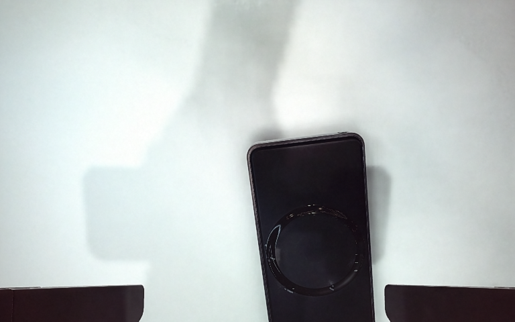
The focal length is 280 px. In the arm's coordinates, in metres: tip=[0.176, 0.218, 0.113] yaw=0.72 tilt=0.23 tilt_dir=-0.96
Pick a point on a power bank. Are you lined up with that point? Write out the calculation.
Power bank: at (305, 203)
Spot straight below the gripper: (264, 220)
Error right in the image ~ 0.025 m
Error up in the image ~ 0.012 m
Image right, in the arm's axes = (cos(yaw), sin(yaw)) = (cos(0.72), sin(0.72)) = (0.752, 0.659)
Image up, in the arm's axes = (-sin(yaw), cos(yaw)) = (-0.659, 0.752)
Move = error right * image right + error up * image up = 0.025 * (0.752, 0.659) + 0.012 * (-0.659, 0.752) = (0.011, 0.025) m
Target = tip + move = (0.176, 0.218) + (0.011, 0.025) = (0.187, 0.243) m
Length of the move = sqrt(0.011**2 + 0.025**2) = 0.027 m
Lined up (within 0.02 m)? 0.027 >= 0.02, so no
